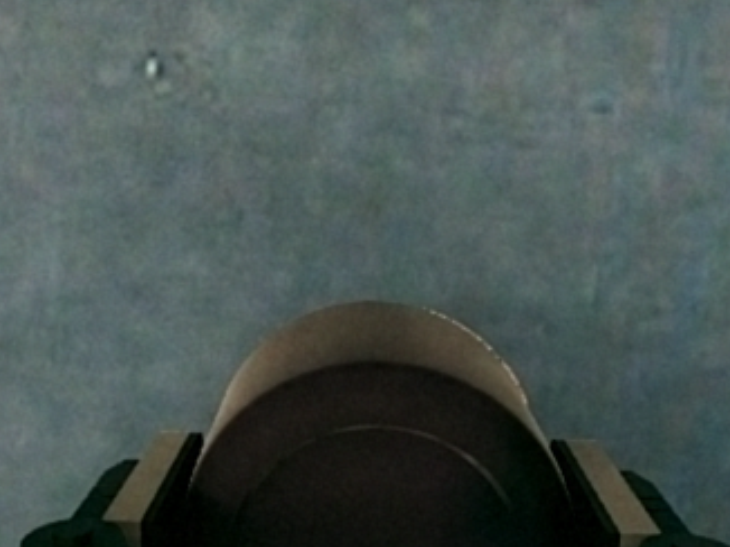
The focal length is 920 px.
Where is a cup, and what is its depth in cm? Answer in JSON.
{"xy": [388, 447], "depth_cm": 12.6}
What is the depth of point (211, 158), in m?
0.208
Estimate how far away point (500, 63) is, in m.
0.208
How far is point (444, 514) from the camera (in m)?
0.128
